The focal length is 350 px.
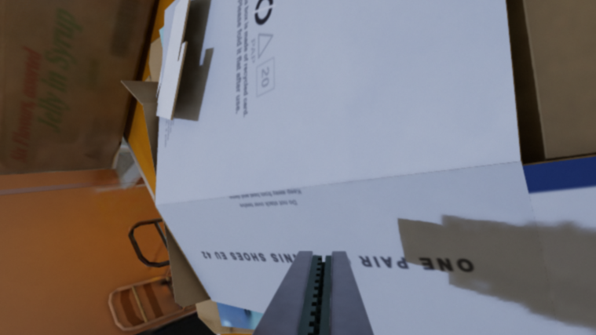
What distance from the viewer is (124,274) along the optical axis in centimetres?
148.0

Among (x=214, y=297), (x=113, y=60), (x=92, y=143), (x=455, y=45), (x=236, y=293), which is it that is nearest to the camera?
(x=455, y=45)

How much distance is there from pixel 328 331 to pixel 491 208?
0.094m

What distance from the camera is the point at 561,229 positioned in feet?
0.380

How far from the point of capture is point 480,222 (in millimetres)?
134

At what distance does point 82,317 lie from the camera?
1.309 metres

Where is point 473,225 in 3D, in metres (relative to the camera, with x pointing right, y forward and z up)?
(0.073, 0.137, -0.024)

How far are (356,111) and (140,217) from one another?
1728mm

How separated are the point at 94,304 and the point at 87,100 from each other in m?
1.162

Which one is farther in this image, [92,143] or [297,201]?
[92,143]

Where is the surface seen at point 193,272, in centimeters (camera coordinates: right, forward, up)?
(-10.3, 36.3, -10.7)

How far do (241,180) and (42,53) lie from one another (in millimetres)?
314

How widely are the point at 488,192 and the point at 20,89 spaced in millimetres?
483

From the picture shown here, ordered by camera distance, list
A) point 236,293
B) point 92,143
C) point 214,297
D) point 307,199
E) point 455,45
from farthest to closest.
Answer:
point 92,143
point 214,297
point 236,293
point 307,199
point 455,45

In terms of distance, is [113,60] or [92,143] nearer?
[113,60]

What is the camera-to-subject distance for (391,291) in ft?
0.613

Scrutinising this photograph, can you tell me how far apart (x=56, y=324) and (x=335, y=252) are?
59.06 inches

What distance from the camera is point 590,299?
12.0 centimetres

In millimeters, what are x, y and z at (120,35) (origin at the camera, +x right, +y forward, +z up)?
(-206, 442, 155)

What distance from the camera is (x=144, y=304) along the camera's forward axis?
4.687 ft

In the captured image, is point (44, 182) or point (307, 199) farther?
point (44, 182)

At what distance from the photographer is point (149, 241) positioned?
1.637 metres

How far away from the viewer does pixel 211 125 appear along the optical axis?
0.912 feet
